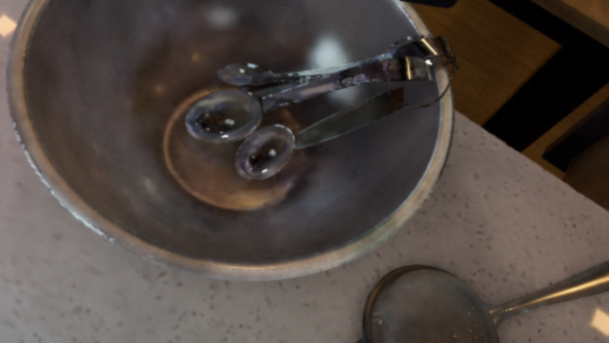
closer to camera (the measuring spoons @ (237, 118) vs the spot at (74, 342)) ... the spot at (74, 342)
the spot at (16, 341) range from camera ... 229 mm
range the small metal strainer @ (435, 326) to the spot at (93, 207) ... 168 mm
